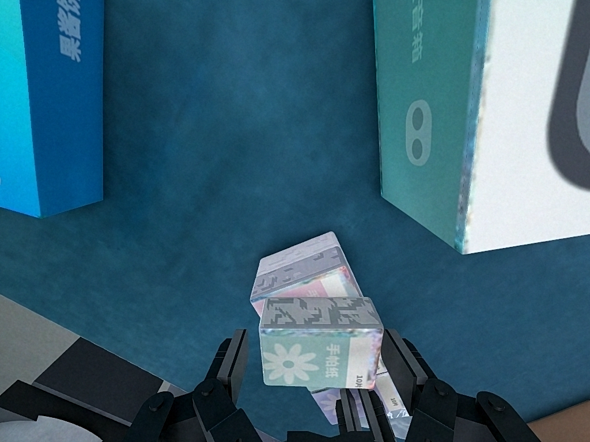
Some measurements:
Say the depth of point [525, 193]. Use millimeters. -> 80 millimeters
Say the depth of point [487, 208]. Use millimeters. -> 82 millimeters
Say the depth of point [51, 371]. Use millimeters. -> 283 millimeters
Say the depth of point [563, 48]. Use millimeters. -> 64 millimeters
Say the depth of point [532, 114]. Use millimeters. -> 70 millimeters
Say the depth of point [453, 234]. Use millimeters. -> 93 millimeters
